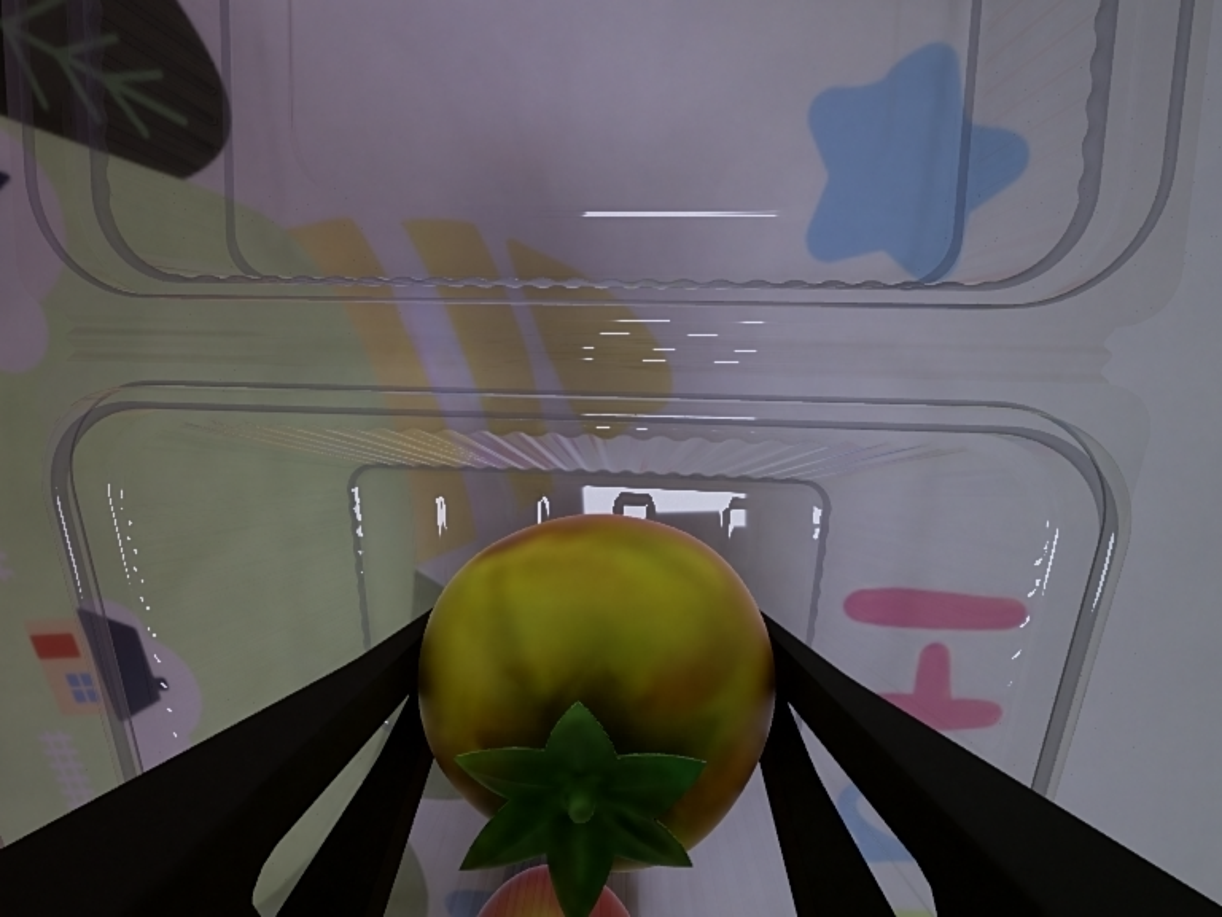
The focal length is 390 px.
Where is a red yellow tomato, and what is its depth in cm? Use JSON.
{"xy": [630, 629], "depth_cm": 6.5}
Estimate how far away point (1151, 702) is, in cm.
13.5
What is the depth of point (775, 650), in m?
0.08
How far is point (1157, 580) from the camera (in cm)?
12.7
